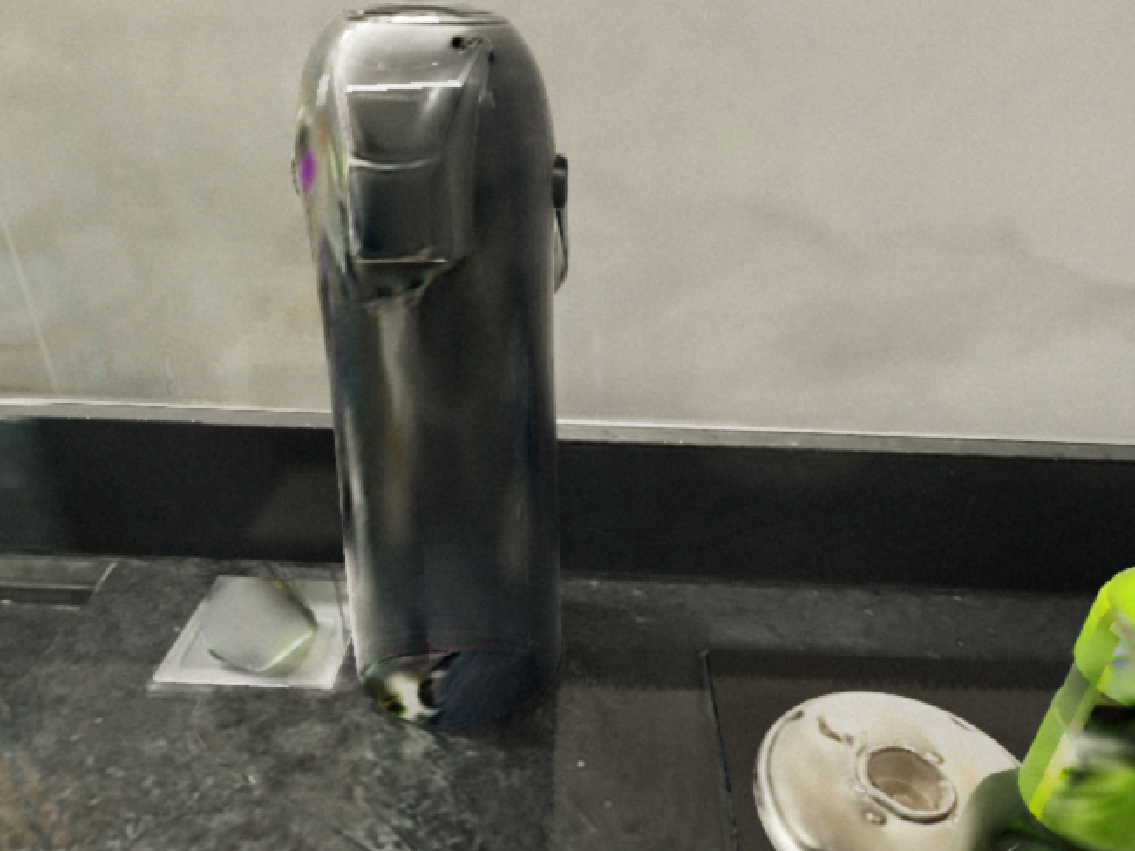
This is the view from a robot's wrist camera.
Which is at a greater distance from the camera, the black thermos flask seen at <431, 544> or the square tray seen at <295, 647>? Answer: square tray
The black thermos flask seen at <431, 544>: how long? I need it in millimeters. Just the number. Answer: 301
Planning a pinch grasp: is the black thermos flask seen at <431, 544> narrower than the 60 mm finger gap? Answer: no
